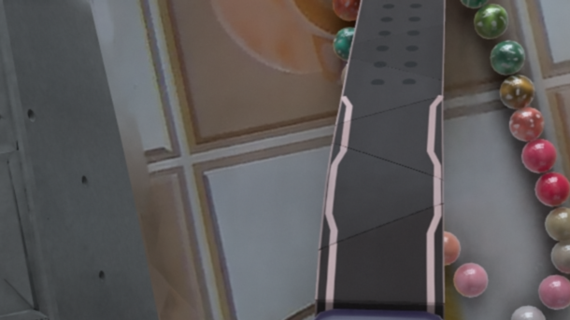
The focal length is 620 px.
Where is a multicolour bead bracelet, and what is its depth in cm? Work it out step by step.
Position in the image: (538, 153)
Endpoints: (511, 76), (544, 172)
Size in pixels = √((544 - 511)² + (172 - 76)²) = 102 px
Actual size ≈ 2.7 cm
Distance = focal length × actual size / size in pixels = 620 × 2.7 / 102 = 16.4 cm
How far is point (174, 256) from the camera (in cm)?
18.2
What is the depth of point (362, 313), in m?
0.10
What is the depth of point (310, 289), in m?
0.18
